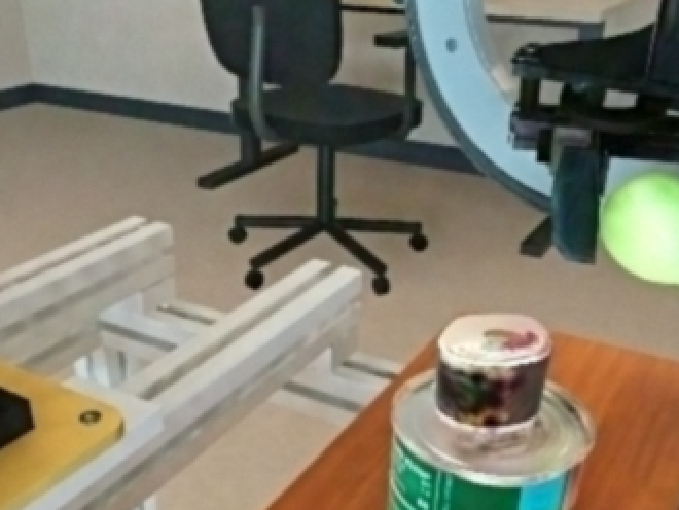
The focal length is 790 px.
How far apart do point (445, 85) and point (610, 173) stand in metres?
0.106

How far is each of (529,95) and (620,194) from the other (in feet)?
0.164

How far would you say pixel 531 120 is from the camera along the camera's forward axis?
0.250 m

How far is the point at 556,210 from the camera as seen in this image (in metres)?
0.252

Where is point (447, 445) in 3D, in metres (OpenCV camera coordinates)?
(0.036, 0.063, 0.255)

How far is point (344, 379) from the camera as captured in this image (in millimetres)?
492

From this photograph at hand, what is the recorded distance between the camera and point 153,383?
37.5 centimetres

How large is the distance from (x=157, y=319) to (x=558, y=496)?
0.373 metres

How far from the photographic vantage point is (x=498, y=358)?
24.1cm

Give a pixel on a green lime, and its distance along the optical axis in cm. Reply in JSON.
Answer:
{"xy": [651, 233], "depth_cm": 25.6}

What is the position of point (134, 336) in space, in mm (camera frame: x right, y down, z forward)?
(-154, 63, 590)

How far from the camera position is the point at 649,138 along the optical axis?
0.238 meters

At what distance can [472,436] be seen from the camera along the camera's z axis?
26.0 centimetres

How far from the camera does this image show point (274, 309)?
0.470 metres

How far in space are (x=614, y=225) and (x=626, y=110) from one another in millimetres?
48
